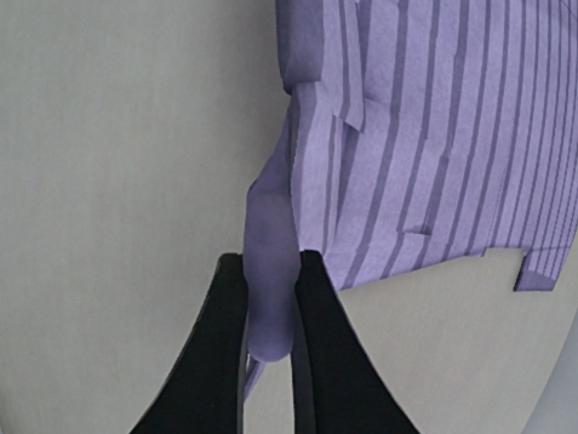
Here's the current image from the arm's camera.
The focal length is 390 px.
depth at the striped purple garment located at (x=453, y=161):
218mm
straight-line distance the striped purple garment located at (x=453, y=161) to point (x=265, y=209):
174mm
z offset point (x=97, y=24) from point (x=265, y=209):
33mm
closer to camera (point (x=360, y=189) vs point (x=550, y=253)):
Point (x=360, y=189)
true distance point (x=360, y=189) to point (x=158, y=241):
92mm
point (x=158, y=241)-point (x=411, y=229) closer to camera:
Point (x=158, y=241)
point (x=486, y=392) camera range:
359mm
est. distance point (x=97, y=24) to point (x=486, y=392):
458mm
